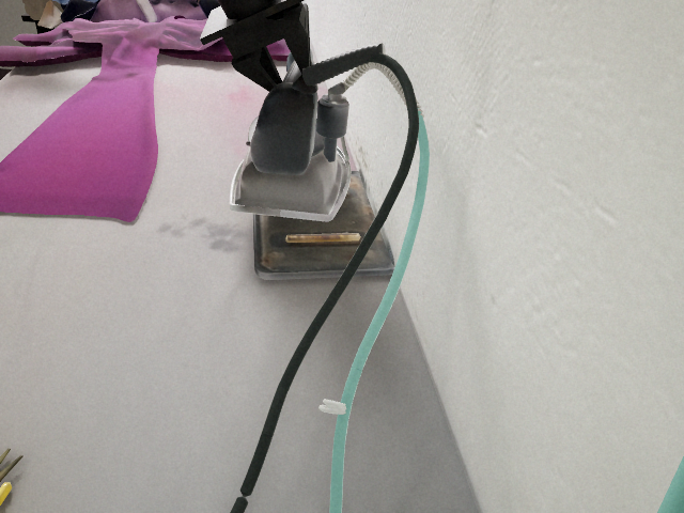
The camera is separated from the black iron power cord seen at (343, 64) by 370 mm.
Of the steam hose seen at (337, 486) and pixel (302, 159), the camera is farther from pixel (302, 159).
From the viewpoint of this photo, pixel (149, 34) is 944 mm away.
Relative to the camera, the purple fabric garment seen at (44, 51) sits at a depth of 842 mm.
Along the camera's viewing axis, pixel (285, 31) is 394 mm out.
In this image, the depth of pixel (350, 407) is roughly 288 mm.
